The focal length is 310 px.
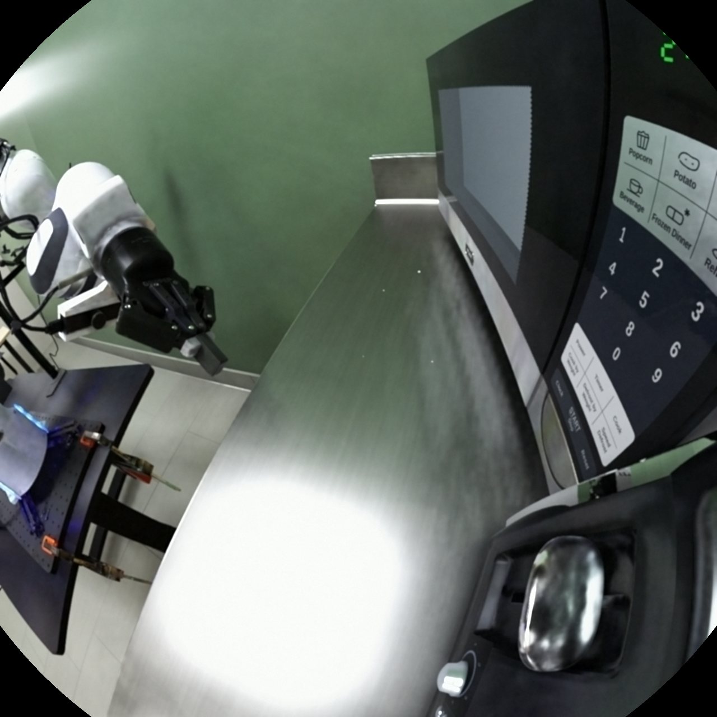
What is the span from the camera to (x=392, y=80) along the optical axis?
0.391 meters

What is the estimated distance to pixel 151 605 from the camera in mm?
150

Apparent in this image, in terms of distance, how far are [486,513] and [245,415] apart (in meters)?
0.218

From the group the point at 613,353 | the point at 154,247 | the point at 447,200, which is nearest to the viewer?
the point at 613,353

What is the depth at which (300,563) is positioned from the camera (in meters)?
0.175

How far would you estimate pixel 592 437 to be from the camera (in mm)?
114

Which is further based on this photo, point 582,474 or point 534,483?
point 534,483

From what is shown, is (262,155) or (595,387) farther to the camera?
(262,155)

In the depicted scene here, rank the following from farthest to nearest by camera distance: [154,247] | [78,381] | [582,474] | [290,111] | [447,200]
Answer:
[78,381] > [290,111] > [447,200] > [154,247] > [582,474]

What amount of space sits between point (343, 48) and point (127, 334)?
584 millimetres

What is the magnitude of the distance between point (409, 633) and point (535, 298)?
22.5 cm

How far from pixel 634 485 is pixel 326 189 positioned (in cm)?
69.9

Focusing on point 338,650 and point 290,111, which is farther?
point 290,111

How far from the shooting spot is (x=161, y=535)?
1.779 feet

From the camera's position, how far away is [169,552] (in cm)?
18.3

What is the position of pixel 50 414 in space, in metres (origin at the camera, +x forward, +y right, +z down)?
(0.463, -0.737, 0.135)

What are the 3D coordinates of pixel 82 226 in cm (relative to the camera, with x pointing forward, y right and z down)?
(18.2, -25.2, -12.1)

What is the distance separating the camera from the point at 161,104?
0.482 meters

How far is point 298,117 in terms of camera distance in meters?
0.486

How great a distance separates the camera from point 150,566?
0.877 metres

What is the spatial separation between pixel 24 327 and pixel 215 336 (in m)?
1.068

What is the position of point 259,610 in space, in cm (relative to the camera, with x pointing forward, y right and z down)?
(15.2, -6.7, 17.1)

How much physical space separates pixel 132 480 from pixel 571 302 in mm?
1752
